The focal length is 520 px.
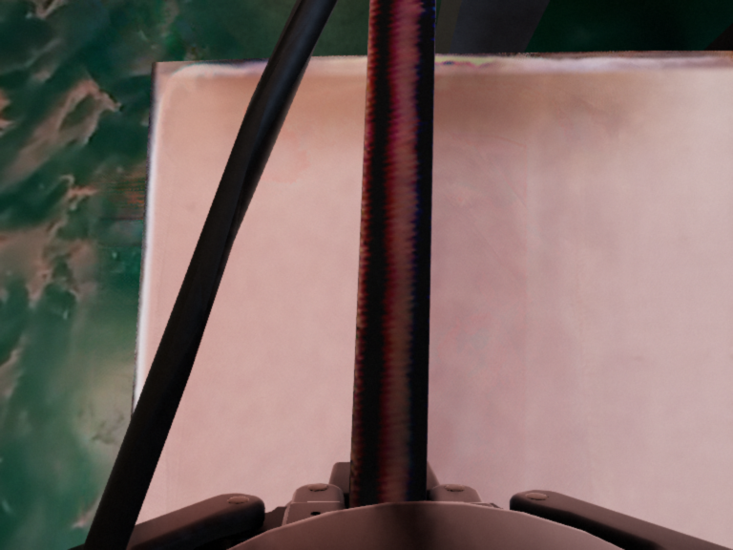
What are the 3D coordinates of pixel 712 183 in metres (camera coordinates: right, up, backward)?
(0.308, 0.081, -0.458)

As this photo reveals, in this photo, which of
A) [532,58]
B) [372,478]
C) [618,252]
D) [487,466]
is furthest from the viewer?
[532,58]

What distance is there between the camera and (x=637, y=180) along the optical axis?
0.460m

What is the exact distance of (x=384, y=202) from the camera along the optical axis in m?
0.141

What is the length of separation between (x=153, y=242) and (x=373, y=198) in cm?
36.8

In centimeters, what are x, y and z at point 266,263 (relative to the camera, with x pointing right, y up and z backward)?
(-8.7, 1.0, -45.2)

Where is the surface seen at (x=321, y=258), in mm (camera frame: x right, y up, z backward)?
(-40, 15, -452)

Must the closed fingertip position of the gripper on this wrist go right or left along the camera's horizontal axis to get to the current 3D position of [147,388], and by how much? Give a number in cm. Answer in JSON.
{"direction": "left", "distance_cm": 3.7}

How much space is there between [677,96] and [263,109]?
517mm

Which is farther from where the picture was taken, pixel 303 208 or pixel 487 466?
pixel 303 208

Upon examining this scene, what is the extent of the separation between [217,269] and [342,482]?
0.089m

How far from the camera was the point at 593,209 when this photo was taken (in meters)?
0.456

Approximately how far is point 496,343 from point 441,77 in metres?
0.248

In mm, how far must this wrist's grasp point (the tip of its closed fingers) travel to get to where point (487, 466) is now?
284

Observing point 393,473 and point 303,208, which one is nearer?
point 393,473

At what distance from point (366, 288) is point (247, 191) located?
6.2 cm

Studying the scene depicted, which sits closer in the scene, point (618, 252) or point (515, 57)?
point (618, 252)

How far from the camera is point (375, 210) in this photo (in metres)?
0.141

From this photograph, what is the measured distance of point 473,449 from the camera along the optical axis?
0.424m

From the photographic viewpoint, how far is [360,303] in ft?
0.448

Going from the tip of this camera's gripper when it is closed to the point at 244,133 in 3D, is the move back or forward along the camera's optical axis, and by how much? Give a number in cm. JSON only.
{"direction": "back", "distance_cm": 9.2}

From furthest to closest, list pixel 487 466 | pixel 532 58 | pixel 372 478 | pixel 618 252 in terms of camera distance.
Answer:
pixel 532 58 > pixel 618 252 > pixel 487 466 > pixel 372 478

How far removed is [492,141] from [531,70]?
8.0cm

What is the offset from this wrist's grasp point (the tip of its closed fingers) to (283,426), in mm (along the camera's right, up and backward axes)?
(-74, -55, -261)

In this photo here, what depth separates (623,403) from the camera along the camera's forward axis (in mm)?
429

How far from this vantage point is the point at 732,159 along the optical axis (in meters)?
0.462

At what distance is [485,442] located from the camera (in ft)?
1.395
